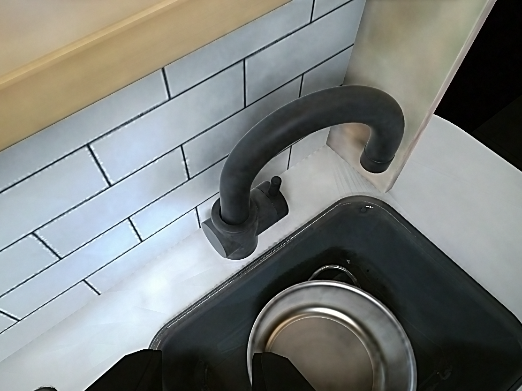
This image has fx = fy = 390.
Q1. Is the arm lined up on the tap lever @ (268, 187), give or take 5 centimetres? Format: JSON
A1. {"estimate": false}

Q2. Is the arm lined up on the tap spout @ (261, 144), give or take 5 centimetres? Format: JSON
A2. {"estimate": false}

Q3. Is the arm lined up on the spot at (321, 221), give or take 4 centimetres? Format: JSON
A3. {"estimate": false}

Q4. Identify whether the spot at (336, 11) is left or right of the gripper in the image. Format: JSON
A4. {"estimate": "right"}

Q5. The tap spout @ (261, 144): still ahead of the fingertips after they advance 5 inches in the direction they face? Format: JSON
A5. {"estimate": false}

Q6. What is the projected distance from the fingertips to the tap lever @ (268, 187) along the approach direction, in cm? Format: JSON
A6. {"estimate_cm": 17.6}

